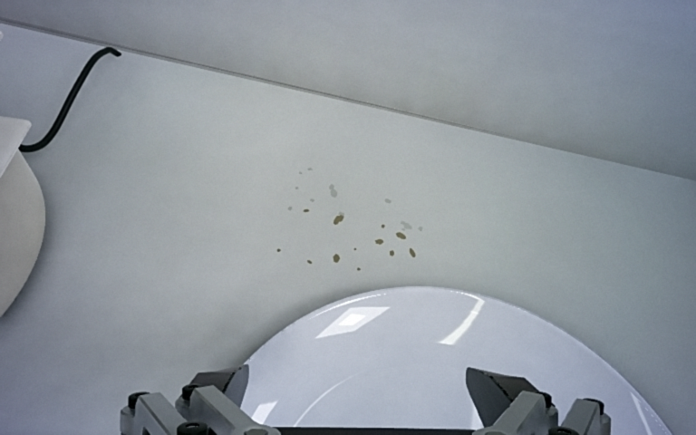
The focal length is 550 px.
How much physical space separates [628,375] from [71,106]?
520mm

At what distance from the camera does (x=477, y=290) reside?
0.43 m

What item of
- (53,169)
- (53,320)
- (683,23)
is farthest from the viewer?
(53,169)

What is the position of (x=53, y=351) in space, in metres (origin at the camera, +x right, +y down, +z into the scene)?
(-0.202, 0.092, 0.375)

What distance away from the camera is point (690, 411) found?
37.8cm

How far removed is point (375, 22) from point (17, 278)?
0.35 metres

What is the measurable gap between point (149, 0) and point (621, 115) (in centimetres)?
46.1

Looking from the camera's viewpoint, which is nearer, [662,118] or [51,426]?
[51,426]

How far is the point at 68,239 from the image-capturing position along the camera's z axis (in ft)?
1.42

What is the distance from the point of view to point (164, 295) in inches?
16.04

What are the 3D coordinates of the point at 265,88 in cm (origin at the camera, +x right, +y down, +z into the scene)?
(-8.5, -13.4, 56.6)

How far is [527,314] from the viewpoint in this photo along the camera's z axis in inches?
15.14

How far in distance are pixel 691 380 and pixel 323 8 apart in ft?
1.38

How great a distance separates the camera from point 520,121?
52.9 cm

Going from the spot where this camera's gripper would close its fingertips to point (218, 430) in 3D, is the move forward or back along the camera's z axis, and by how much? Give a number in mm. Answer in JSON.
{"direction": "back", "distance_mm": 101}

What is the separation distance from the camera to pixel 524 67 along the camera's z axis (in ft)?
1.59

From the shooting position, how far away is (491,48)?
47.9cm

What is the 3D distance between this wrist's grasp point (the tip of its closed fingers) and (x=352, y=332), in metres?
0.15

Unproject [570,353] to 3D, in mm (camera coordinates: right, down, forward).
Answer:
(152, 93, 373)

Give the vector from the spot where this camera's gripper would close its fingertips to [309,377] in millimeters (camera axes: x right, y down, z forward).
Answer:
(-29, 41, 131)

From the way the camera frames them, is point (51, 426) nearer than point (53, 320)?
Yes

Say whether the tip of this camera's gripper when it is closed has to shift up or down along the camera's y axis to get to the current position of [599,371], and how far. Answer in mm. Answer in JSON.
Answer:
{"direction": "down", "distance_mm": 38}

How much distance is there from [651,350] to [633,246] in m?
0.10

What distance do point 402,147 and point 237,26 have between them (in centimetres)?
19.9

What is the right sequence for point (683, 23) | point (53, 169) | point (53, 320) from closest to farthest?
point (53, 320) < point (683, 23) < point (53, 169)

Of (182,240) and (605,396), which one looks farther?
(182,240)

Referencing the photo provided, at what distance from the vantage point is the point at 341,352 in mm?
374
